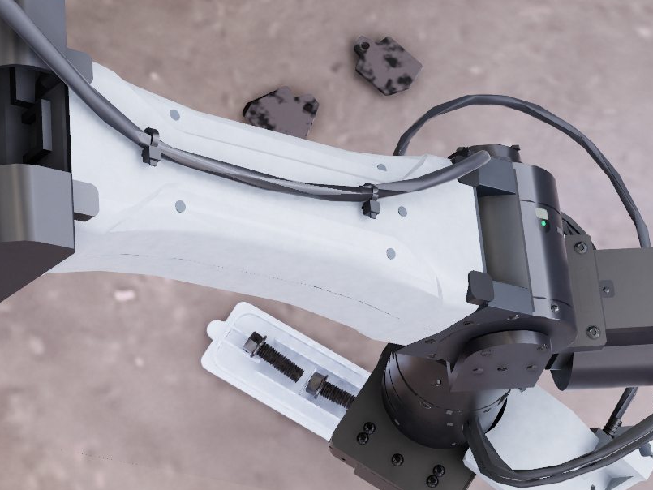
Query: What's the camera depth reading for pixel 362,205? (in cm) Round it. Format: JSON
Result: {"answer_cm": 69}
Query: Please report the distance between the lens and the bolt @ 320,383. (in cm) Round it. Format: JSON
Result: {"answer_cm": 100}
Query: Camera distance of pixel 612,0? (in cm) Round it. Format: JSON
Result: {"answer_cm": 112}
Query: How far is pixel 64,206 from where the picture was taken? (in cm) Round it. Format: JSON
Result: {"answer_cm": 60}
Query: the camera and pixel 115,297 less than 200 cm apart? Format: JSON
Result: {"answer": true}
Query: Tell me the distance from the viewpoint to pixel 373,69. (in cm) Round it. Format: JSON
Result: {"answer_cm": 108}
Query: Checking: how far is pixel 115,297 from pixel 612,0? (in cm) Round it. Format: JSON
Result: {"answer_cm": 34}
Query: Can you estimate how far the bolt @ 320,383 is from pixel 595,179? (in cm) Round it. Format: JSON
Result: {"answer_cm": 20}
